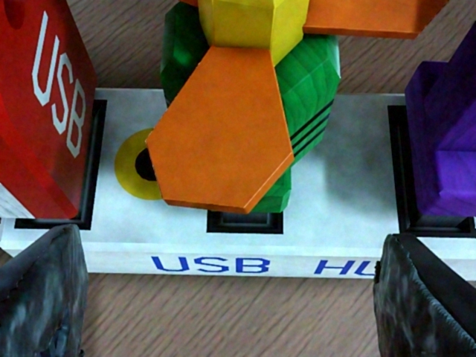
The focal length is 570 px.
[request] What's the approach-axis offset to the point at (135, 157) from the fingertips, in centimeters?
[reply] 7.2 cm forward.
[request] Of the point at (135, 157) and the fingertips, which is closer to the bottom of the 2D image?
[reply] The fingertips are closer to the bottom edge than the point at (135, 157).
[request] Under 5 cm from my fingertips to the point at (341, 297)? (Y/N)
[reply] N
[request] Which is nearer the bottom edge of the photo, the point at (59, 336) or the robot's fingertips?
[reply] The point at (59, 336) is nearer the bottom of the photo than the robot's fingertips.
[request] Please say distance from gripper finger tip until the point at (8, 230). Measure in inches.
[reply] roughly 3.6 in
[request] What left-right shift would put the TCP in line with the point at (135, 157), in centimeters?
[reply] 3.0 cm to the left, roughly.
